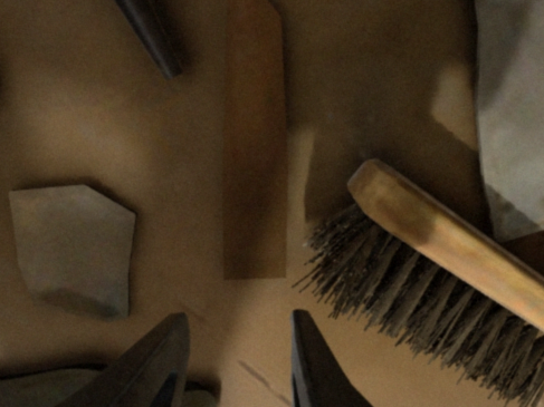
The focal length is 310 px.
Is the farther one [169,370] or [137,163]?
[137,163]

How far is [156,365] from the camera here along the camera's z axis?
0.231 feet

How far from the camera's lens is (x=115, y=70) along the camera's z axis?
95mm

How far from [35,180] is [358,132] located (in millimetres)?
113

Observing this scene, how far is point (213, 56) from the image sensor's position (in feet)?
0.306

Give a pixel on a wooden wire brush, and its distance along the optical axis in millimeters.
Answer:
(463,320), 107 millimeters

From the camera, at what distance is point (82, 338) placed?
0.144 meters

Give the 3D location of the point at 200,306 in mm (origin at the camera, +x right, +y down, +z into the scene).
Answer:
(-31, 44, 136)

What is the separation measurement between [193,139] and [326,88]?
46mm

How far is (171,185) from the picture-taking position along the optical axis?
0.112 metres

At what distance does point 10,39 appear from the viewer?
0.299ft

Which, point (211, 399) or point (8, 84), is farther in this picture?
point (211, 399)

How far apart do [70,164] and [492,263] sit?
13.9cm

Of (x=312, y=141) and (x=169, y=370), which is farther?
(x=312, y=141)

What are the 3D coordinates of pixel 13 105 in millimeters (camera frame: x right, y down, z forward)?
(-82, -31, 99)

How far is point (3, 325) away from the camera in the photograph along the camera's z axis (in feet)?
0.461

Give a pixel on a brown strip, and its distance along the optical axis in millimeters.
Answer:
(261,250), 120 millimeters

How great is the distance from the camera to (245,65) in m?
0.092

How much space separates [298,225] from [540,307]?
8.2cm
